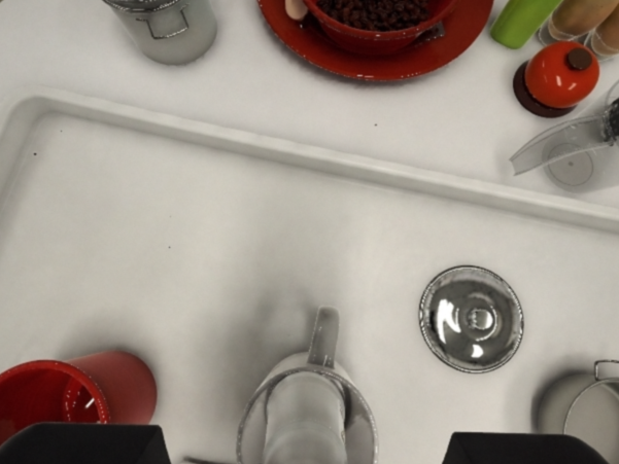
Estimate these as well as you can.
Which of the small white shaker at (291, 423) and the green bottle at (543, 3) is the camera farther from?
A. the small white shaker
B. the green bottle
B. the green bottle
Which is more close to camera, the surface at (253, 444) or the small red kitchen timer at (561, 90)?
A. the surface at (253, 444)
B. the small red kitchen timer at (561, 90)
A. the surface at (253, 444)
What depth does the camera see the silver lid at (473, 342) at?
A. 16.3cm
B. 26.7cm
B. 26.7cm
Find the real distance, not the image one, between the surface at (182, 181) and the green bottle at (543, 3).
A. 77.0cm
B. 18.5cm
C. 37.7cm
C. 37.7cm
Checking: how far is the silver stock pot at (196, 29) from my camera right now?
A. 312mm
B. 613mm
A. 312mm
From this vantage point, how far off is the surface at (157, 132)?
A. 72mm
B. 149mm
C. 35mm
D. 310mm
D. 310mm
